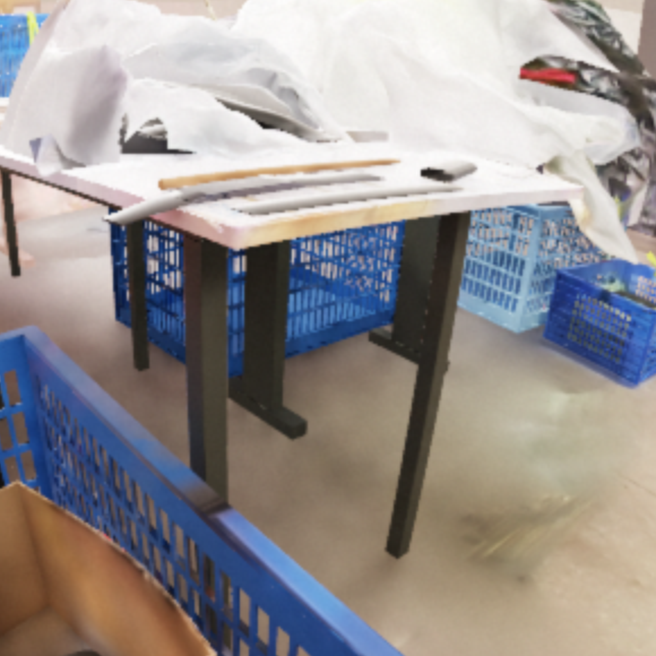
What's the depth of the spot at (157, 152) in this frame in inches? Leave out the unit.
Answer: 31.0
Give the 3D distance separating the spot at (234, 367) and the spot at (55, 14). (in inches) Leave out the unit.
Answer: 47.1
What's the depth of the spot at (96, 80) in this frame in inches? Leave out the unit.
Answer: 27.0
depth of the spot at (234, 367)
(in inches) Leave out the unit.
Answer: 73.2
